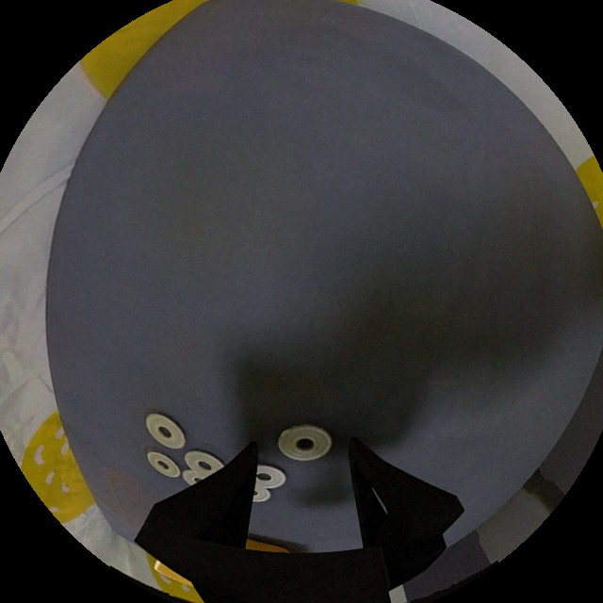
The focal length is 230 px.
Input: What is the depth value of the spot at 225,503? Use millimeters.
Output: 56 millimeters
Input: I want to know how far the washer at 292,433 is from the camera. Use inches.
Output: 4.5 inches
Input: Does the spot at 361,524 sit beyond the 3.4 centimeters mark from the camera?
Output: Yes
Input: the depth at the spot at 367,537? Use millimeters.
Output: 60 millimeters
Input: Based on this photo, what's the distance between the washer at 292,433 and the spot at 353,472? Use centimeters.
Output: 4.2 centimeters
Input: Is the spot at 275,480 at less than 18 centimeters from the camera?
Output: Yes
